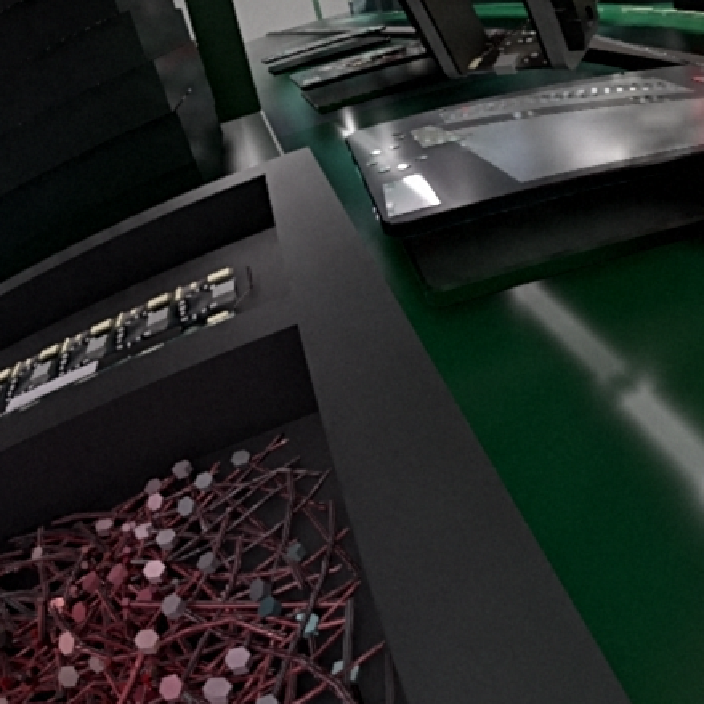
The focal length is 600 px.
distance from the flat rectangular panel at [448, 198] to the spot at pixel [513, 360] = 63 millimeters
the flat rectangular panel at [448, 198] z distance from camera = 196 millimeters
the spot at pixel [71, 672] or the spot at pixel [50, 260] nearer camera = the spot at pixel [71, 672]
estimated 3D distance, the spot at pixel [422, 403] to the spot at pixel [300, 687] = 44 millimeters
